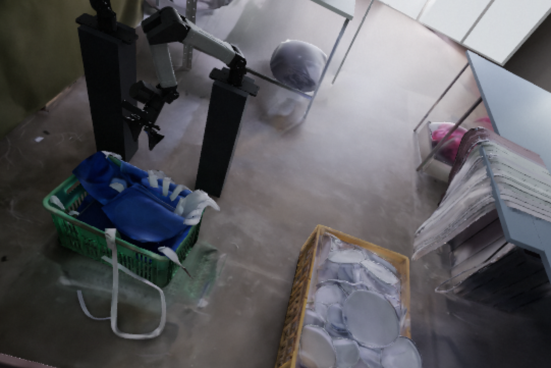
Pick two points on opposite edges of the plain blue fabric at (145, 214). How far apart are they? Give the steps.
Real size ~ 20.5 cm
Opposite edges: (126, 235), (160, 200)
Size in pixels = sqrt((160 - 126)**2 + (235 - 200)**2) = 49 px
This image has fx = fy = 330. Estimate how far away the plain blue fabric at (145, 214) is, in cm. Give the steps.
Distance from the camera = focal length * real size / size in pixels = 330 * 20.5 / 49 = 138.1 cm
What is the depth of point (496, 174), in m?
1.548
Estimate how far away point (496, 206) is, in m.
1.444
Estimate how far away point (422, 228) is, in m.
2.003
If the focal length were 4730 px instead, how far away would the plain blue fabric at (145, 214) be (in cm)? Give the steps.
Distance from the camera = focal length * real size / size in pixels = 4730 * 20.5 / 49 = 1978.9 cm
